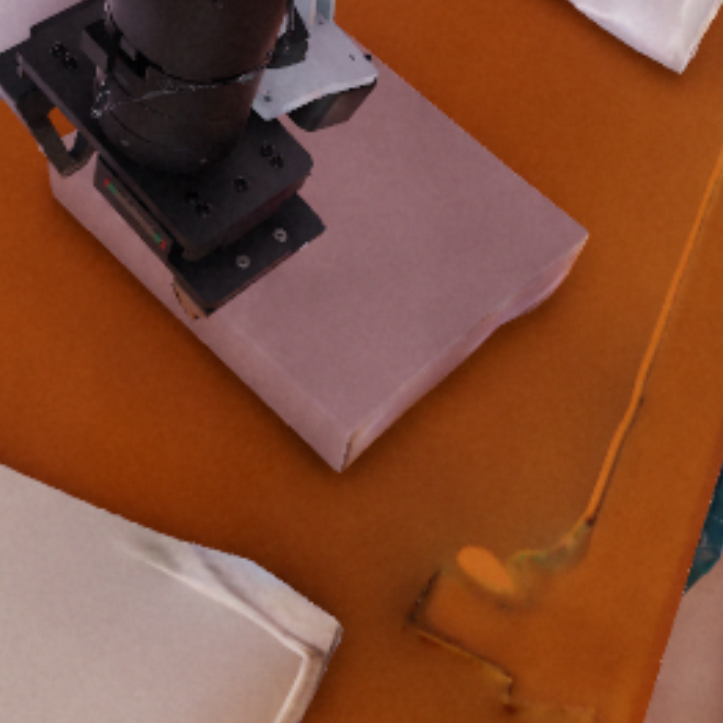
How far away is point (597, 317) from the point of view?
64.3cm

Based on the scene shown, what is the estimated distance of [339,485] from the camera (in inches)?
21.94

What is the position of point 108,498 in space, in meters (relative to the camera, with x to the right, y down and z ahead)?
(-0.130, 0.071, 0.533)

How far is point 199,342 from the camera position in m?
0.590

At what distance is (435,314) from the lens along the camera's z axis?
1.855 ft

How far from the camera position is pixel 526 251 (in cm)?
59.9

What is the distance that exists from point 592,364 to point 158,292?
0.258 m

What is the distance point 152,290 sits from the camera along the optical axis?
593 millimetres

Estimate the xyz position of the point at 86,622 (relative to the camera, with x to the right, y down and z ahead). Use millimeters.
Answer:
(-126, 120, 469)

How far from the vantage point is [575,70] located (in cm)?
75.3

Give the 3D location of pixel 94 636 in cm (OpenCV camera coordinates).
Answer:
(-12.1, 12.5, 46.6)

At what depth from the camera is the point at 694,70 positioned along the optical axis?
0.773m

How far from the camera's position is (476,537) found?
55.4cm
